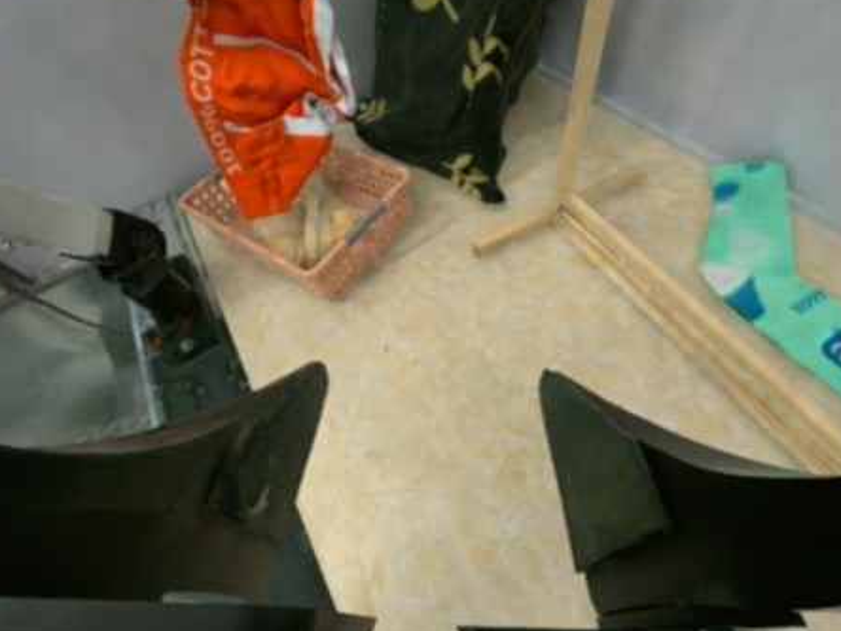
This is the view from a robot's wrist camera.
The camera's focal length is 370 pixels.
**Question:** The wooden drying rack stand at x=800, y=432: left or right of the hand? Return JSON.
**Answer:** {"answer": "right"}

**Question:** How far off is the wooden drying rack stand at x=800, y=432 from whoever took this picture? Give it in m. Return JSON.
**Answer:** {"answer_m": 0.341}

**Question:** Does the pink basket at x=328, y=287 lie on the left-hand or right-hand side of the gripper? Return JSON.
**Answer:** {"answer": "left"}

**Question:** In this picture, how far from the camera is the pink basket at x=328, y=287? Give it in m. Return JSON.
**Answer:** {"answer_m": 0.486}

